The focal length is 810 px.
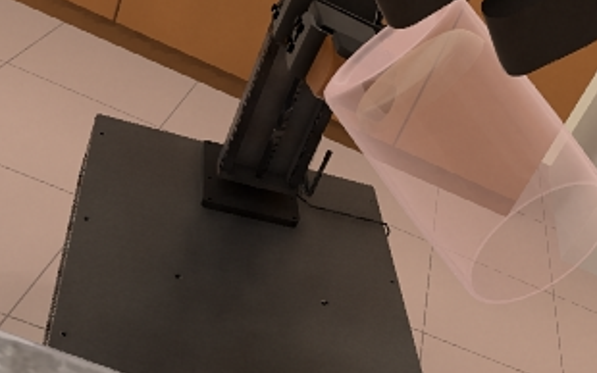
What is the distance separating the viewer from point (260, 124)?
4.670 ft

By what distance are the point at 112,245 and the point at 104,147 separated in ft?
0.823

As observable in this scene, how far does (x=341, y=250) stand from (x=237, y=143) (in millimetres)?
261

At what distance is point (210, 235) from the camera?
1371mm

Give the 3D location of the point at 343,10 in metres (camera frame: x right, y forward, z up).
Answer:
(0.019, 0.332, 0.071)

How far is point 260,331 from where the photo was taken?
1.227m

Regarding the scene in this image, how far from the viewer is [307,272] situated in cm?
137.7

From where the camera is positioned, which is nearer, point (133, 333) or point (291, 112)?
point (133, 333)

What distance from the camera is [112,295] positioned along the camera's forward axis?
3.913 feet

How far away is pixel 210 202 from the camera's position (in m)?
1.419

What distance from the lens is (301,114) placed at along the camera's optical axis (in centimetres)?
141.7

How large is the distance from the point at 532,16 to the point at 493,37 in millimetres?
13

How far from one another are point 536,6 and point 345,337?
43.34 inches

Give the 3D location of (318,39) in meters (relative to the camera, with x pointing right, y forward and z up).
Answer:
(0.008, 0.292, 0.052)

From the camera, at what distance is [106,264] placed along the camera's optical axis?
123.9 centimetres
